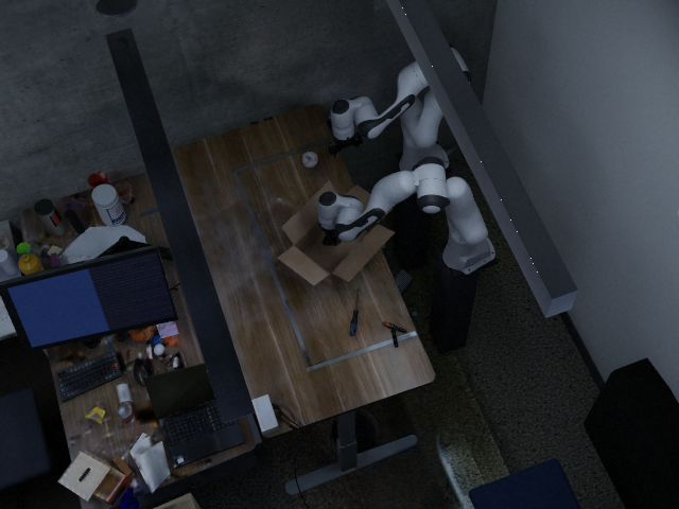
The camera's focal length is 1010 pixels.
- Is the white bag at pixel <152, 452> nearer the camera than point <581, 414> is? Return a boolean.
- True
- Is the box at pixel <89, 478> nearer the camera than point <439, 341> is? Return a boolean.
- True
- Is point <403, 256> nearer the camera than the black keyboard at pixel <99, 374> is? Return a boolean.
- False
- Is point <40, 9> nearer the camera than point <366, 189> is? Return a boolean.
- True
